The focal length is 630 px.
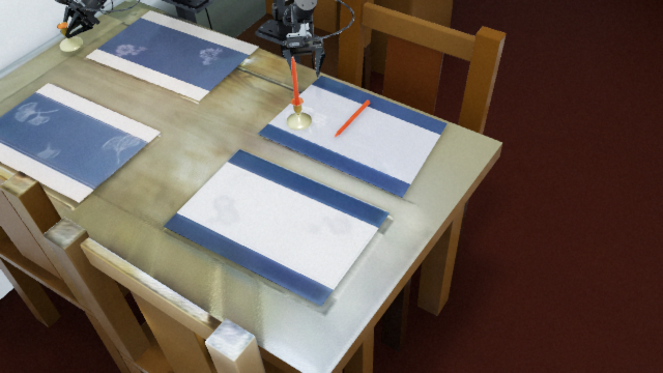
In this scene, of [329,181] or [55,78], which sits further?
[55,78]

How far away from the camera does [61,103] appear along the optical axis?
1.815m

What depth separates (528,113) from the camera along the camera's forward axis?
9.355 feet

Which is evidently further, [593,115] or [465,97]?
[593,115]

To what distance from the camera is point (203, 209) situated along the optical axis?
59.68 inches

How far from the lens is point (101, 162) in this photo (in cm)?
164.2

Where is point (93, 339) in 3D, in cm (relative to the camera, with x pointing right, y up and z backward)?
(-81.3, -52.2, -215.0)

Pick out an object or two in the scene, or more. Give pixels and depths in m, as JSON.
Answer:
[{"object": "brass candle holder", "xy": [296, 119], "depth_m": 1.701}, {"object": "white placemat", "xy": [232, 211], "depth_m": 1.508}, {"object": "blue placemat", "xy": [190, 53], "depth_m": 1.958}]

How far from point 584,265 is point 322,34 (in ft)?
4.373

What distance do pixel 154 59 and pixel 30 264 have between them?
27.81 inches

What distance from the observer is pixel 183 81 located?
186.2 cm

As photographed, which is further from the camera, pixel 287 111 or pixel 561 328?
pixel 561 328

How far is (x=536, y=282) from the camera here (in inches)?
88.13

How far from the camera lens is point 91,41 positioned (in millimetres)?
2031

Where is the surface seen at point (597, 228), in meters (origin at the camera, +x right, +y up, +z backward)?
(1.010, -0.159, -2.392)

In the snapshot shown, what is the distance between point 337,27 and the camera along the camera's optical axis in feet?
9.997

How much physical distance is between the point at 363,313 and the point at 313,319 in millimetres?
104

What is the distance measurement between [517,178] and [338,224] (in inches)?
52.96
